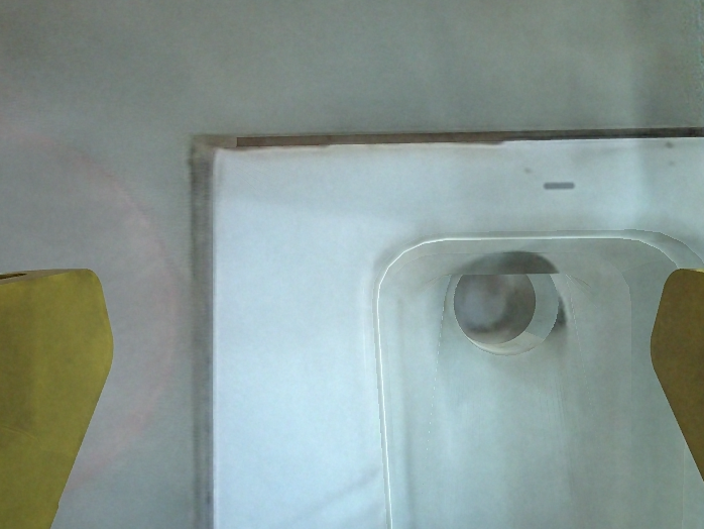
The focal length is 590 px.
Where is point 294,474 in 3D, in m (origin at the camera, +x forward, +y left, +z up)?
(0.398, 0.039, -0.141)

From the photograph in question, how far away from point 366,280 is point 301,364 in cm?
7.2

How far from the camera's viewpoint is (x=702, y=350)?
71mm

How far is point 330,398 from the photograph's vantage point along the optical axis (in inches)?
15.68

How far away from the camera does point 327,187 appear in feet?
1.319

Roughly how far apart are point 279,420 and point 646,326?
0.300 m

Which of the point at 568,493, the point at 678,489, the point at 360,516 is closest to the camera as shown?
the point at 360,516

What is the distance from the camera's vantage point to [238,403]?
15.80 inches

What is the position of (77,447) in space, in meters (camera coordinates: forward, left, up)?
(0.075, 0.035, -0.023)

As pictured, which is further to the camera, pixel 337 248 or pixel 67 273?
pixel 337 248

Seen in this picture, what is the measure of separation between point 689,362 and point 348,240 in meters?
0.331

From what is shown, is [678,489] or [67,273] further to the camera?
[678,489]

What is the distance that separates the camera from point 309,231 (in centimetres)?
40.2

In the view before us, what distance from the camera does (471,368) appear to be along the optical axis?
514 mm

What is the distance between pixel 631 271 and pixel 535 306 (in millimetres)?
113

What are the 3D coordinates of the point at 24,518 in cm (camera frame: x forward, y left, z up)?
(6.4, 3.5, -2.7)

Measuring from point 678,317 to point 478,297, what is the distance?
20.24 inches

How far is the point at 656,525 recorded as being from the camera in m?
0.454

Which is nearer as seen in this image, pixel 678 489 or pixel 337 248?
pixel 337 248

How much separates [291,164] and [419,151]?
3.42 inches

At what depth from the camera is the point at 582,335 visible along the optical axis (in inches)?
19.86

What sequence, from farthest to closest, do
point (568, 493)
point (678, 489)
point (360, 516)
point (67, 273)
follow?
point (568, 493), point (678, 489), point (360, 516), point (67, 273)

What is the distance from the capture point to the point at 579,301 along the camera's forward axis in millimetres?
506
